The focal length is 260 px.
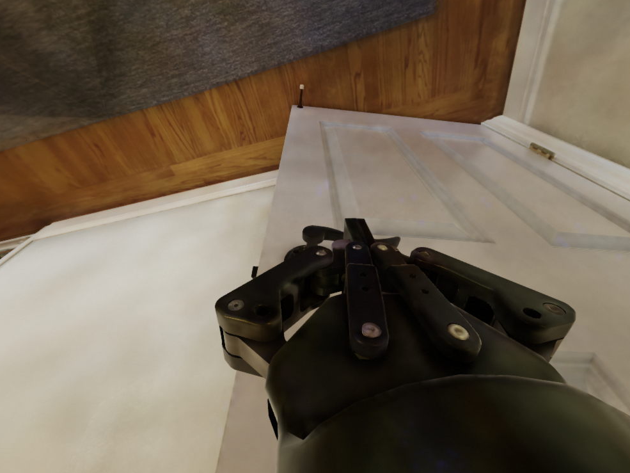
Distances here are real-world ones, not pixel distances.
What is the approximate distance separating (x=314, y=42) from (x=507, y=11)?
66.3cm

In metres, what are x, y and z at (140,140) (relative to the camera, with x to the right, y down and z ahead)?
(-0.762, -0.420, 1.099)

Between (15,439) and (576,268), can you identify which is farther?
(15,439)

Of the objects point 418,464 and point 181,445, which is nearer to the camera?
point 418,464

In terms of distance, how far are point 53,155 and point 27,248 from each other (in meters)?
0.471

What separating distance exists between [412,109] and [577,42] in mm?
474

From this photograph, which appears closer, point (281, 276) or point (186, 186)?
point (281, 276)

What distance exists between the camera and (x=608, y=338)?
0.285m

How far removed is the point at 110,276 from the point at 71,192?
2.431 ft

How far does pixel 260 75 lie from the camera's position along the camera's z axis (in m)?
0.963

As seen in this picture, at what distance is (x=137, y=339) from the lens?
0.619 m

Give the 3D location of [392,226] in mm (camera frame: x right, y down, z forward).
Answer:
(126, -18, 420)

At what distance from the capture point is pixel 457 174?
0.612 m

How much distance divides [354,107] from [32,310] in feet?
4.370

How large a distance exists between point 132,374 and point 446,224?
0.697 m

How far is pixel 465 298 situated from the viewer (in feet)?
0.360

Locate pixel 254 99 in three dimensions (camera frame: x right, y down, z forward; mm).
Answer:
(-244, -550, 1013)

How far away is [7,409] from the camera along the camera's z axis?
1.814 ft

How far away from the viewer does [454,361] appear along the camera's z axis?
0.074 metres

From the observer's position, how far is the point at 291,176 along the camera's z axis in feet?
1.677

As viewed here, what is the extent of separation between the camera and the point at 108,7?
822mm

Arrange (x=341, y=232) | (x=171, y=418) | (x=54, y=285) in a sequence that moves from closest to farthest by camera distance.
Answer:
(x=341, y=232)
(x=171, y=418)
(x=54, y=285)

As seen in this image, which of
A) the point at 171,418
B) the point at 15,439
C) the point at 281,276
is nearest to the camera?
the point at 281,276
